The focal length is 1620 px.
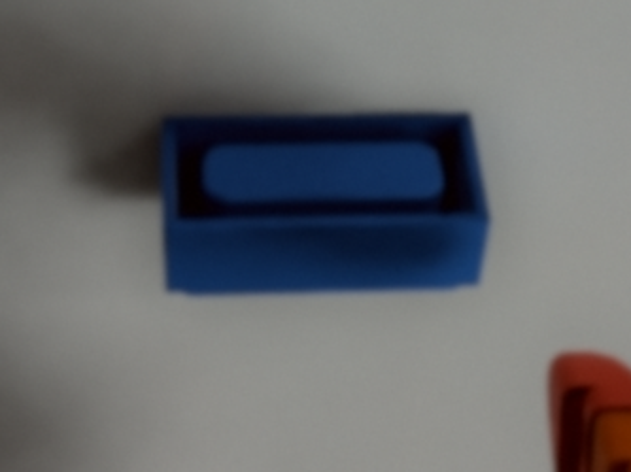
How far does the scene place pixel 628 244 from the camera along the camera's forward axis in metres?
0.18

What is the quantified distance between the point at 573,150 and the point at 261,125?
3.4 cm

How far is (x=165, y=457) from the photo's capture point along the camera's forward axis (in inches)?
8.25

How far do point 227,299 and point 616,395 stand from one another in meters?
0.06

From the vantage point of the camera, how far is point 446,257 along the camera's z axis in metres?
0.16

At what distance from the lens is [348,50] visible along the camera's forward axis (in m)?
0.16

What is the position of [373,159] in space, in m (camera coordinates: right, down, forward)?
(0.006, -0.008, 0.163)

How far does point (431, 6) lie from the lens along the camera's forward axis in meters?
0.16

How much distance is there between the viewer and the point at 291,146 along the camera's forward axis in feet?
0.54

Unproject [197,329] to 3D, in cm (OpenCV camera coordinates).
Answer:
(-1.4, 1.1, 19.1)

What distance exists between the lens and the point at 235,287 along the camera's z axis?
162 millimetres

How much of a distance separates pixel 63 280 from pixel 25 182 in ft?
0.05

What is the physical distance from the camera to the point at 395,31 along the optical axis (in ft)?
0.52

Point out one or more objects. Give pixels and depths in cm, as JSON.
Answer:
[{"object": "blue rectangular block", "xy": [295, 236], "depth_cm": 15.7}]
